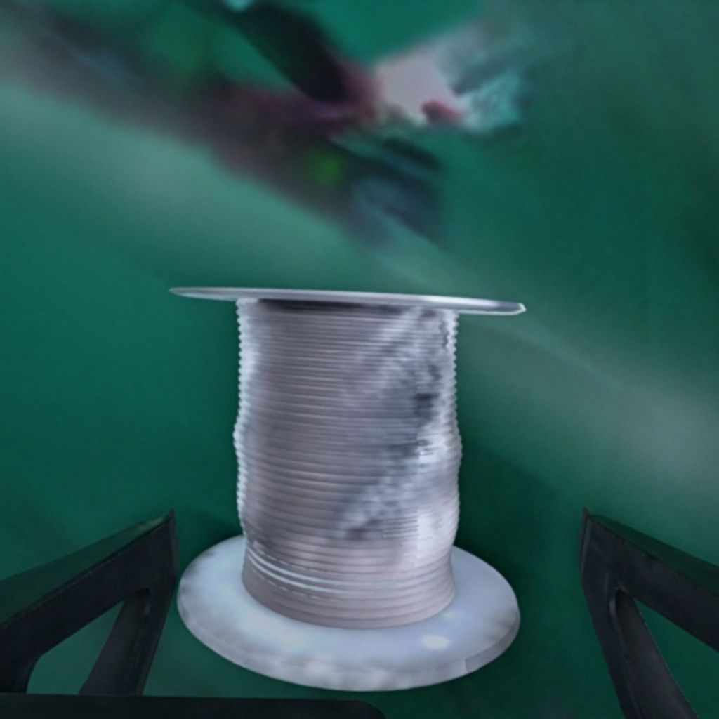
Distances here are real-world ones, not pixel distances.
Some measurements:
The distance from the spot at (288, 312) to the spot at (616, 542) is 7.9 centimetres.
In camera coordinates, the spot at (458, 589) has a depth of 11.8 centimetres.
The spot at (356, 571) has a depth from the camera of 10.0 centimetres.
